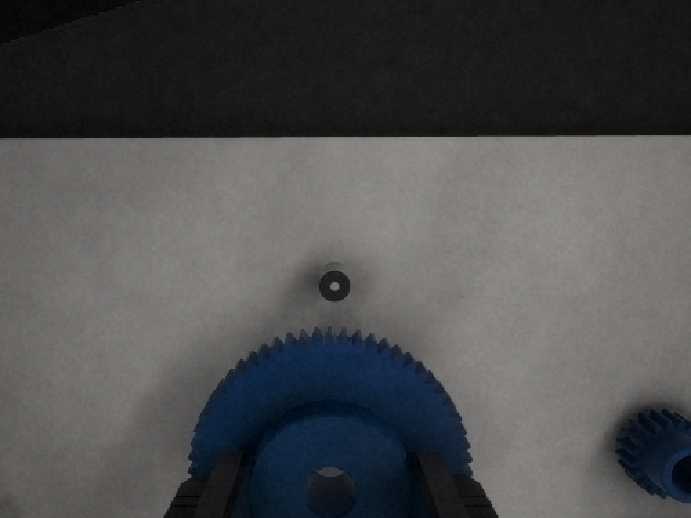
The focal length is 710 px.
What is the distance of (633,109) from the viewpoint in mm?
197

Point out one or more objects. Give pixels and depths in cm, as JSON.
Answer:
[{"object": "small blue gear", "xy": [654, 462], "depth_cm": 18.3}, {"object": "large blue gear", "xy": [296, 392], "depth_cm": 15.3}]

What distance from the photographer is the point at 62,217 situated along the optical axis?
0.19m

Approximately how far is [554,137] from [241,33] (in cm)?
8.9

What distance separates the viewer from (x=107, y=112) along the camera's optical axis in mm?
194

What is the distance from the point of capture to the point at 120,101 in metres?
0.19

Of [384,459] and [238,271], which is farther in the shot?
[238,271]

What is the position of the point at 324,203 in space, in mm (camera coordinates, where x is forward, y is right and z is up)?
(191, -6, 15)

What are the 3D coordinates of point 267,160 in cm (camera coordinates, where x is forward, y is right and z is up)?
(18.9, -2.1, 2.6)

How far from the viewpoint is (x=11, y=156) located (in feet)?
0.62

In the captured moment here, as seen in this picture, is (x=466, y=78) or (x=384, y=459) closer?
(x=384, y=459)

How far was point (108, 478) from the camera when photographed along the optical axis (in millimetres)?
197

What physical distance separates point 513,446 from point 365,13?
12.6 centimetres

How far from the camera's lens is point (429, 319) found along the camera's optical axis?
0.20 metres

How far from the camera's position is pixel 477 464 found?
0.20m

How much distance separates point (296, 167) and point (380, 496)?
0.290 feet

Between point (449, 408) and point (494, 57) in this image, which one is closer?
point (449, 408)

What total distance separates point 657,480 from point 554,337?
0.04 m
